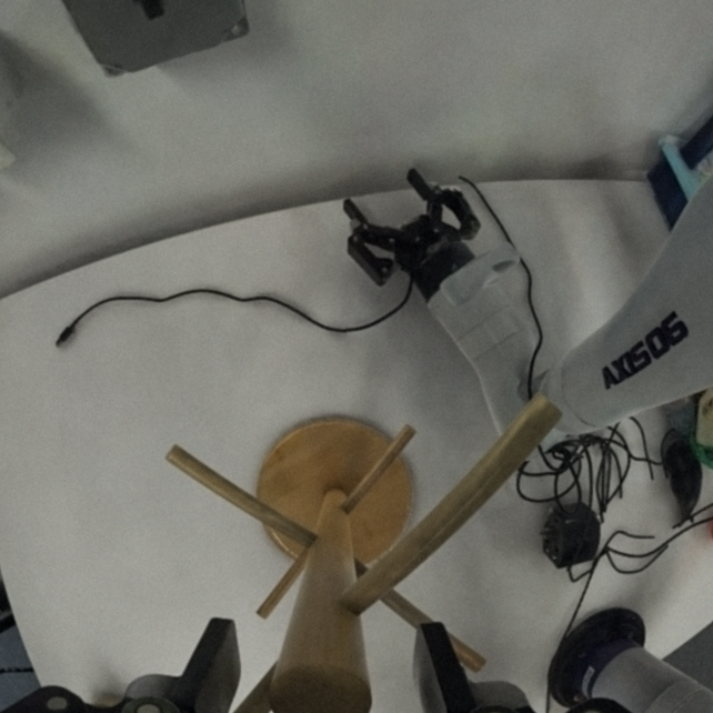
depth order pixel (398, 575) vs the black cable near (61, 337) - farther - the black cable near (61, 337)
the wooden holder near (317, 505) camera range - 38.4 centimetres
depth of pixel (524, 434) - 8.7 centimetres
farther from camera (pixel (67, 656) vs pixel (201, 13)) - pixel (67, 656)
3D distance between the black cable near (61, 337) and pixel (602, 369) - 57.0 centimetres
